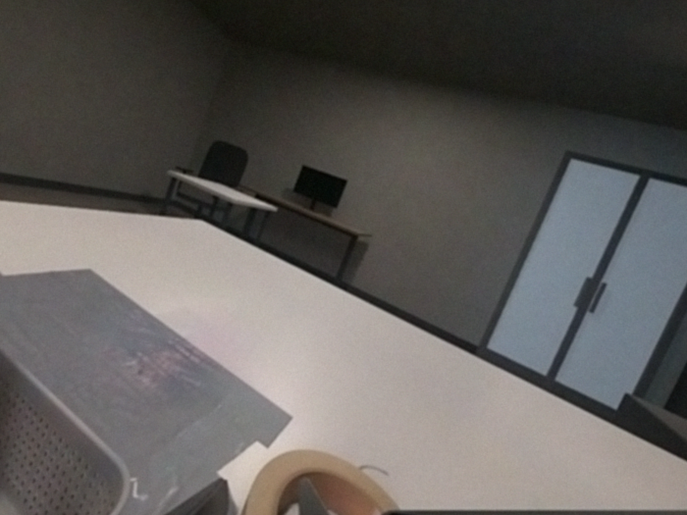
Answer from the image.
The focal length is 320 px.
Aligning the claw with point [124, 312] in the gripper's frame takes 18.6 cm left and 8.0 cm down.
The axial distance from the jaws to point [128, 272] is 34.8 cm.
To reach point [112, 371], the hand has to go left.
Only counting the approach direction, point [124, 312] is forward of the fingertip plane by 24.3 cm.
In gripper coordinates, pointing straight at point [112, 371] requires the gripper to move down.
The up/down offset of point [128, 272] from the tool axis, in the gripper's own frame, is 7.8 cm down.
